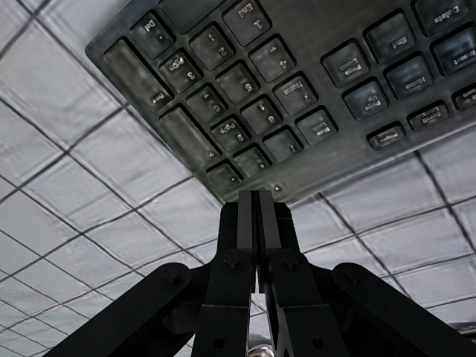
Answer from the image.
Can you confirm point [378, 118] lies to the right of the end effector? Yes or no?

yes

Tell me how much farther the gripper must advance to line up with point [319, 21].

approx. 1.5 inches

Quick check: fingertips to point [378, 118], along the approach axis, how far?

approx. 1.4 inches

How far do the fingertips need to slide left or right to match up with point [319, 21]?

1.0 inches to the right

Relative to the gripper, how far over to the left or right is point [224, 18]?

0.5 inches to the left

